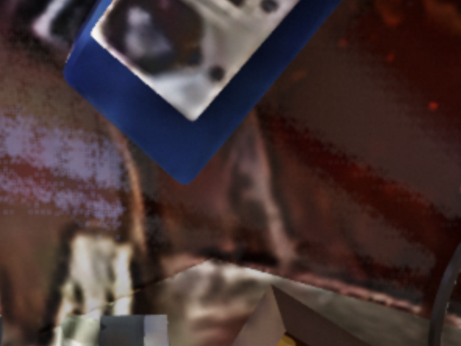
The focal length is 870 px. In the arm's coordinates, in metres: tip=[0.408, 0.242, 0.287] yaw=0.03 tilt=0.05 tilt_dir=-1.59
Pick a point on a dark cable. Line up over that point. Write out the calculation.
Dark cable: at (443, 290)
Where the gripper would land: (94, 93)
Offset right in the image ≈ 0.165 m
Offset up in the image ≈ -0.093 m
Image right, in the arm's axes = (cos(yaw), sin(yaw)) = (cos(0.03), sin(0.03)) = (1.000, 0.030)
Image up, in the arm's axes = (-sin(yaw), cos(yaw)) = (-0.030, 1.000)
Move = offset right × image right + offset up × image up = 0.165 × (1.000, 0.030) + (-0.093) × (-0.030, 1.000) = (0.168, -0.088) m
Target = tip + move = (0.408, 0.242) + (0.168, -0.088) = (0.576, 0.154) m
Distance to move = √(0.168² + (-0.088)²) = 0.190 m
Lined up before the move (within 0.02 m)? 0.190 ≥ 0.02, so no
